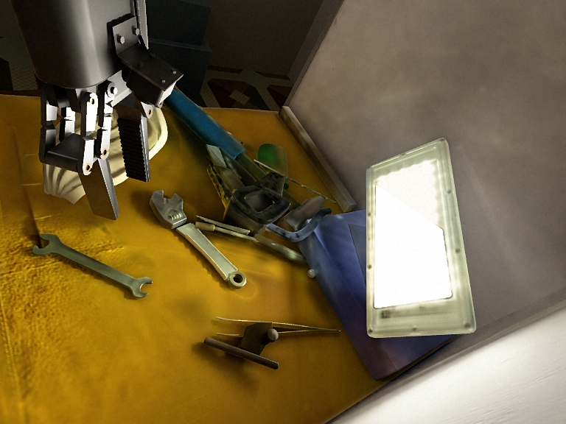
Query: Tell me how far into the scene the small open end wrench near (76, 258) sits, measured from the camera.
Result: 0.354 meters
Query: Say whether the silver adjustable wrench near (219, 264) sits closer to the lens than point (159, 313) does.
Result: no
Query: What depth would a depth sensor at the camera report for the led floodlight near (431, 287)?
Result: 0.365 meters
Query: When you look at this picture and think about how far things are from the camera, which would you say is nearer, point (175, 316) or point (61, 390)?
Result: point (61, 390)
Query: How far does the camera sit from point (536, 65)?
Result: 0.372 meters
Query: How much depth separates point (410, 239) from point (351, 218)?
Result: 0.109 meters
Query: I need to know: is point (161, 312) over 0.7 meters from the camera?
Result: no
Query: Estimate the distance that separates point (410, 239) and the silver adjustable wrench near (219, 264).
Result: 0.218 meters
